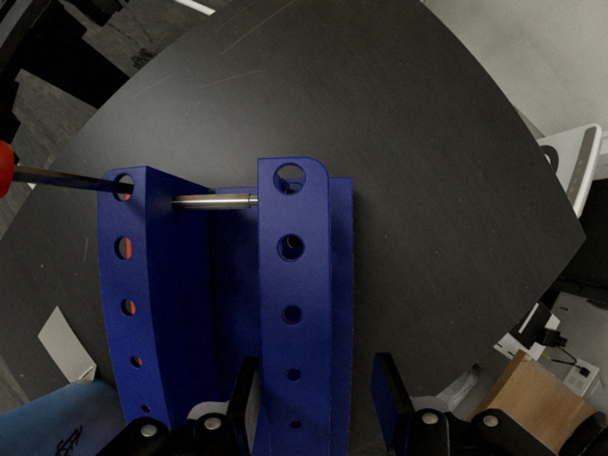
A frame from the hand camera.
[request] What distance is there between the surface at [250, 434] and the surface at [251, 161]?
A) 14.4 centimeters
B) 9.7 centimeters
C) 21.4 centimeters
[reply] A
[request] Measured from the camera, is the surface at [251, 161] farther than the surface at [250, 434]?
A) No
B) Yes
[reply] B
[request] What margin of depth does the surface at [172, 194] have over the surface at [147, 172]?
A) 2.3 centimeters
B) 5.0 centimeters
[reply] A
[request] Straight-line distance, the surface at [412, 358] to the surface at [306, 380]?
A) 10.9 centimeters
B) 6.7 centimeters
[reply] A
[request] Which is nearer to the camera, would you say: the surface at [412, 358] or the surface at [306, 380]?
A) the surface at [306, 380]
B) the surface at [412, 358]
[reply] A
